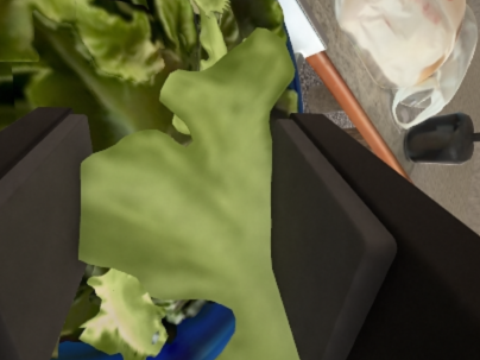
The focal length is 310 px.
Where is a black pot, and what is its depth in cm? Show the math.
Pixel: (449, 136)
Edges: (444, 114), (444, 163)
Apparent span = 163 - 114 = 49 px
Actual span ~ 12.9 cm
Depth = focal length * actual span / apparent span = 310 * 12.9 / 49 = 81.6 cm
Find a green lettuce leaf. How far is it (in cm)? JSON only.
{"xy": [178, 195], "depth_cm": 6.1}
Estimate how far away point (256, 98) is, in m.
0.063
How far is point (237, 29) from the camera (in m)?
0.220
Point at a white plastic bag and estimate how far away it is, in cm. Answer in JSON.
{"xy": [435, 26], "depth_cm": 59.7}
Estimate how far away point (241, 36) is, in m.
0.228
